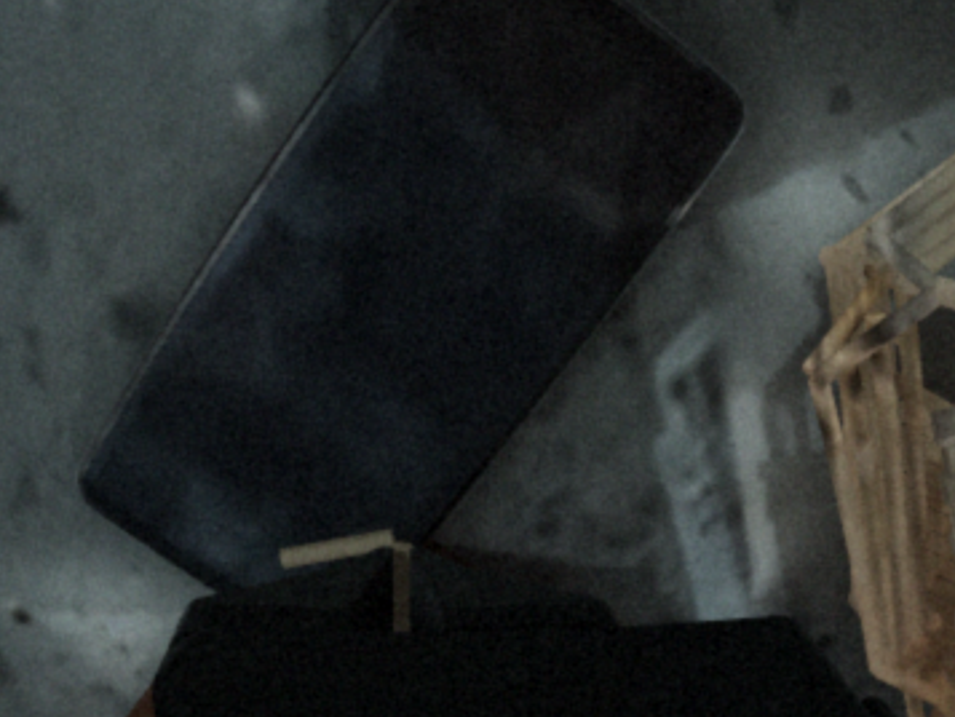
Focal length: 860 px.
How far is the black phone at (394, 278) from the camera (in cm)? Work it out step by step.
True size ≈ 7.9 cm
Edge pixels: (258, 176), (548, 394)
Apparent size = √((548 − 258)² + (394 − 176)²) = 363 px
Depth = focal length × true size ÷ apparent size = 860 × 7.9 ÷ 363 = 18.7 cm
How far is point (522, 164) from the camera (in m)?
0.178
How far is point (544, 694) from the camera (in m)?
0.078
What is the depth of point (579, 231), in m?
0.181
